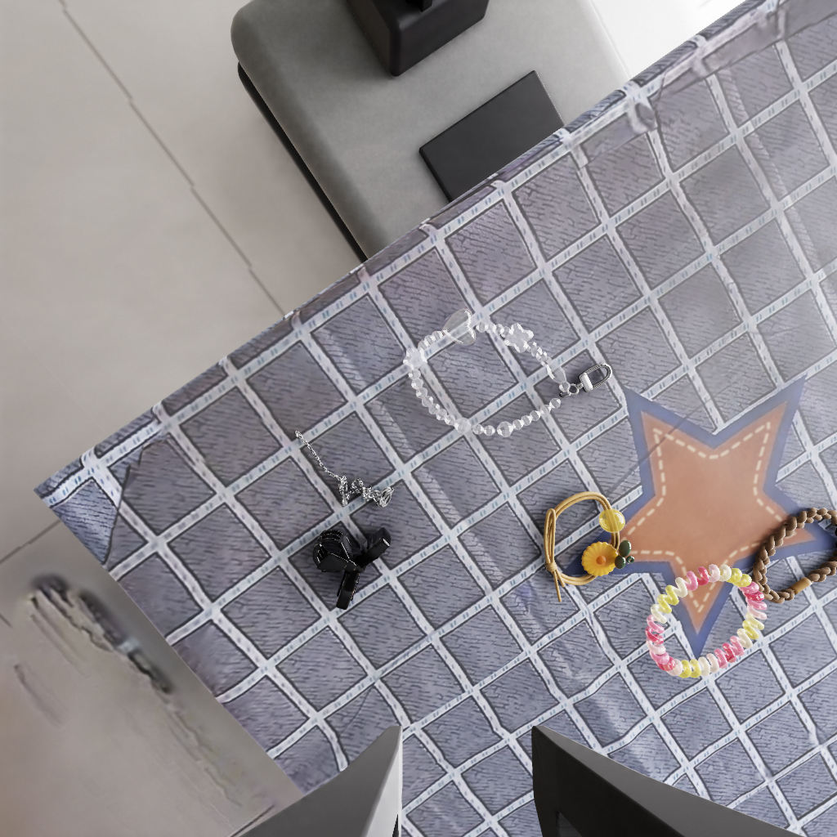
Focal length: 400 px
wrist-cam fingertip alignment to the yellow hair tie @ (x=597, y=555):
right: 88 mm; up: 11 mm
fingertip closer (the braided hair tie @ (x=794, y=588) or the silver chain necklace):
the silver chain necklace
point (x=178, y=429) lateral position vs fingertips:
left: 130 mm
